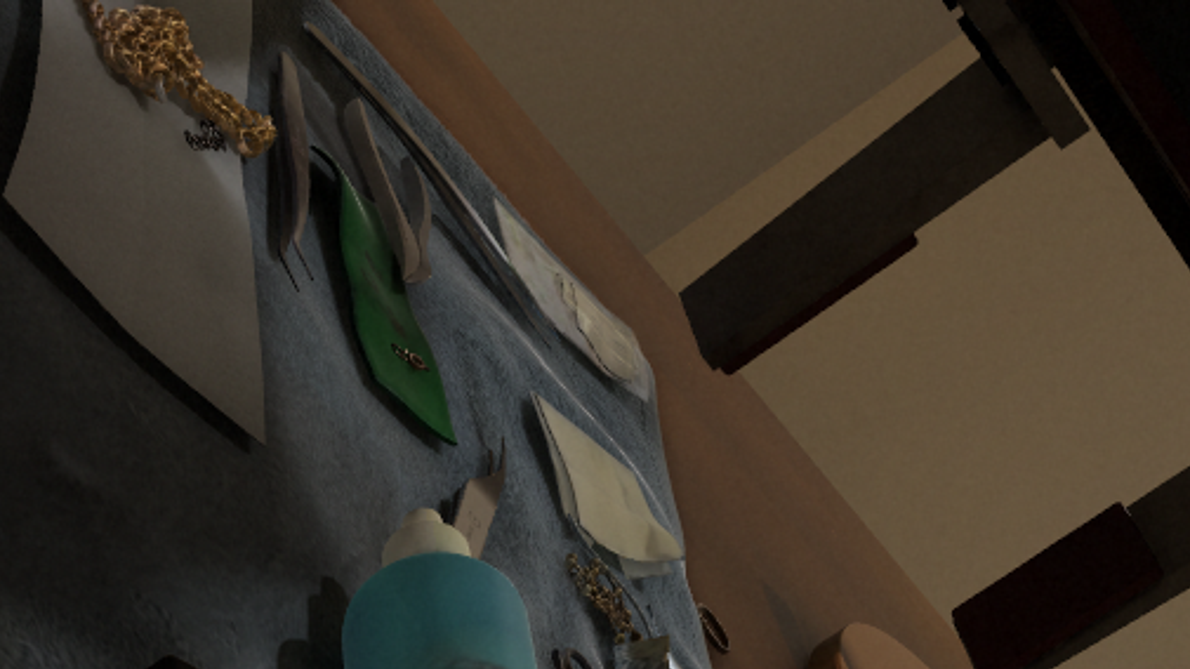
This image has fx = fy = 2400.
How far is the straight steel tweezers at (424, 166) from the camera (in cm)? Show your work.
True size ≈ 12.2 cm
Opposite edges: (315, 26), (560, 341)
Size in pixels = √((560 − 315)² + (341 − 26)²) = 399 px
Depth = focal length × true size ÷ size in pixels = 2400 × 12.2 ÷ 399 = 73.4 cm
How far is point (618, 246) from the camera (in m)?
1.048
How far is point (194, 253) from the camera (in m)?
0.511
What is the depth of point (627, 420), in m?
0.790
